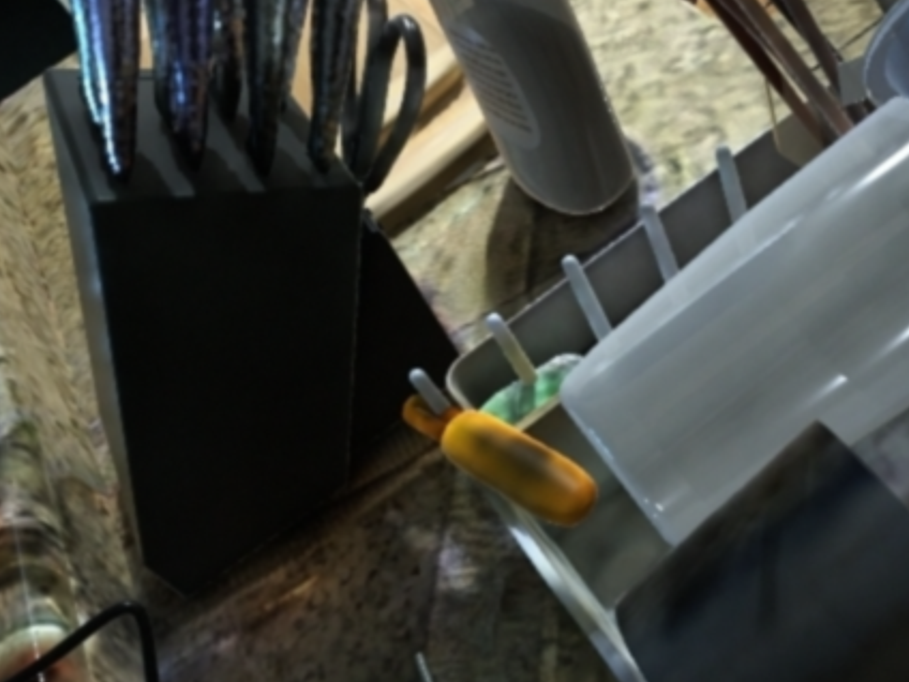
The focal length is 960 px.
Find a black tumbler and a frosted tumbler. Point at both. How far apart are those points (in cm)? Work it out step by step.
Black tumbler: pixel (736, 659), depth ≈ 26.7 cm
Frosted tumbler: pixel (826, 299), depth ≈ 32.3 cm
Gap in the image plane ≈ 11.3 cm
Depth gap = 32.3 - 26.7 = 5.6 cm
Straight-line distance = sqrt(gap in the image plane^2 + depth gap^2) = sqrt(11.3^2 + 5.6^2) = 12.6 cm
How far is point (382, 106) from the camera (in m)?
0.451
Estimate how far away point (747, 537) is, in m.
0.280
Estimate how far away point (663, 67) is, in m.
0.634
